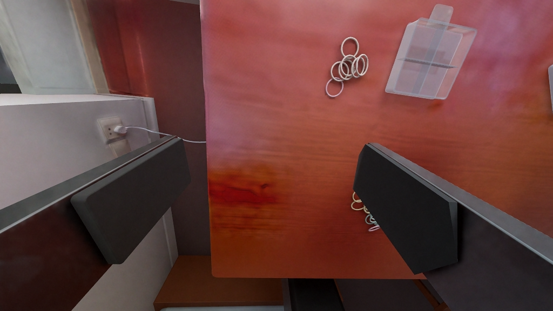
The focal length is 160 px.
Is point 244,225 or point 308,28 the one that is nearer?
point 308,28

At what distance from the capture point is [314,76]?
0.179 meters

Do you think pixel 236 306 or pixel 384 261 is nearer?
pixel 384 261

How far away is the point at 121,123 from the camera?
0.650m

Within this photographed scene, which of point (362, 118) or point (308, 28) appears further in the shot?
point (362, 118)

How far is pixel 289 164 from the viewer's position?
21.4 centimetres

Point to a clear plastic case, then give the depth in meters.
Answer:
(447, 47), 0.175 meters

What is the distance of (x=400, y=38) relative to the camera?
17.1cm

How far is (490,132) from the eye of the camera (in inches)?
8.51

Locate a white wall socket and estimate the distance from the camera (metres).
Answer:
(114,123), 0.620 metres

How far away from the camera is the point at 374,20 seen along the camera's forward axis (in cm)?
16.4

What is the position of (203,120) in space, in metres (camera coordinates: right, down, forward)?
(-0.394, -0.191, 0.876)

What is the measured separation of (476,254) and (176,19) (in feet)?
3.418

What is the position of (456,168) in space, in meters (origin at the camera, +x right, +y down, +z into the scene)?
(0.258, 0.018, 0.233)

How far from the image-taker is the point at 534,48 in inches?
7.19

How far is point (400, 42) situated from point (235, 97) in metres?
0.185

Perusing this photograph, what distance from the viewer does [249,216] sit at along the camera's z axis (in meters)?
0.240

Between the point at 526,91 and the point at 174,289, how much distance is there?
153.2cm

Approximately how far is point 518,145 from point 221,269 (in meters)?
0.481
